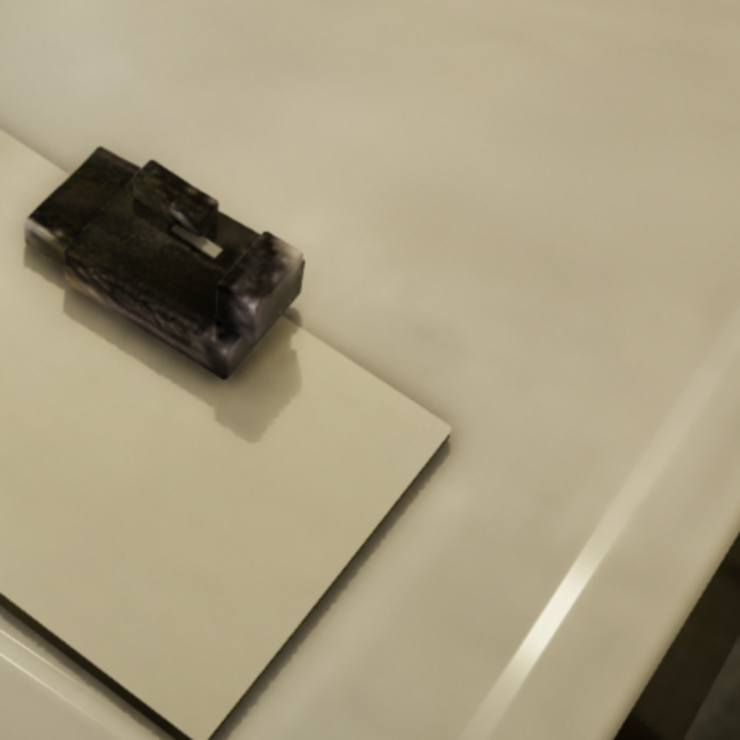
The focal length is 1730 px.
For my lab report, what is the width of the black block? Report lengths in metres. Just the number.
0.066

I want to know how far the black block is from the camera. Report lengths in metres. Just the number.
0.737

